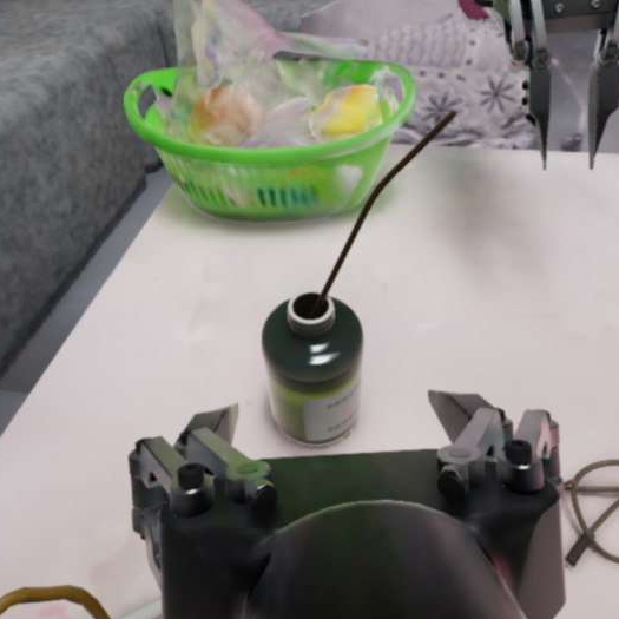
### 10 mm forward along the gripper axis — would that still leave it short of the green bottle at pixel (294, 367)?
yes

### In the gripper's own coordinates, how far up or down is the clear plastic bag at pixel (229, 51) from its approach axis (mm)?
220 mm up

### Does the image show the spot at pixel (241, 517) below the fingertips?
yes

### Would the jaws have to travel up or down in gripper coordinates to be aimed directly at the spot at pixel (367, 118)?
up

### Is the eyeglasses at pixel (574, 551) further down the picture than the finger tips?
yes

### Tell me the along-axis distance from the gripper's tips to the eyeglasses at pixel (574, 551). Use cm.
~1.9 cm

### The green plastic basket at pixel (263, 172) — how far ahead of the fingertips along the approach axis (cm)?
~18.8 cm

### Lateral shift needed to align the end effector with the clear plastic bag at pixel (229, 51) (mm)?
70 mm to the left

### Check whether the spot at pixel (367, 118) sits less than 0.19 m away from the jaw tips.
no

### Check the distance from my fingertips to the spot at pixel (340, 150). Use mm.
~228 mm

